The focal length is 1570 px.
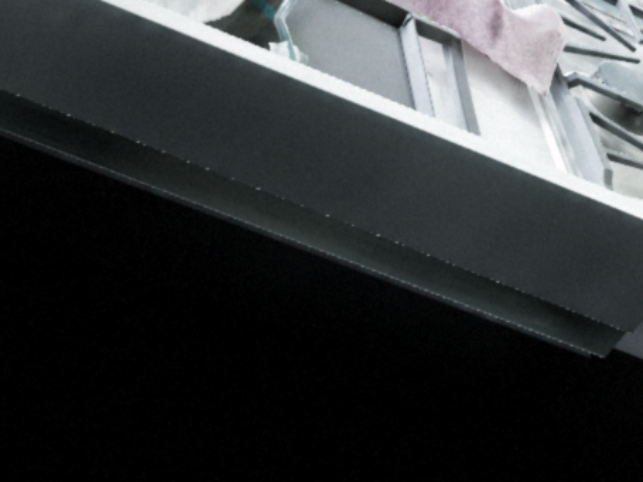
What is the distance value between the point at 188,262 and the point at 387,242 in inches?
6.10

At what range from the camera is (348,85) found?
1.146 metres

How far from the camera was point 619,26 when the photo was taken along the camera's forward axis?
1818mm

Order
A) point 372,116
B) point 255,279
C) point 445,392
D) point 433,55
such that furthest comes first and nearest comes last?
point 433,55, point 445,392, point 255,279, point 372,116

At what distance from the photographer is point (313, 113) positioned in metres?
1.133

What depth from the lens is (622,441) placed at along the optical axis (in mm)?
1412

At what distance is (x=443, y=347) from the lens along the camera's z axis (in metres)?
1.291

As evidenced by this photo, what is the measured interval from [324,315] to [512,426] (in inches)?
8.41

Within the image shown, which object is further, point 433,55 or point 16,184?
point 433,55

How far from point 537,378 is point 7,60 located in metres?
0.524

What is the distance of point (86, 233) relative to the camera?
1.186 metres

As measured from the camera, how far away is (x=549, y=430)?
1.395m

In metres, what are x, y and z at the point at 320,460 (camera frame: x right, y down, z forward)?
(-0.001, 0.189, 1.359)

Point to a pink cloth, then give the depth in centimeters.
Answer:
(529, 40), 152.4 centimeters

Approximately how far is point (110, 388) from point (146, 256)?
14.0 centimetres

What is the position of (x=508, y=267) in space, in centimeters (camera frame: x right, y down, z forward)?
(14.7, 2.1, 123.9)

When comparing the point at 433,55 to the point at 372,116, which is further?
the point at 433,55

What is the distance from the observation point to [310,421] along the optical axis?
133.0 cm
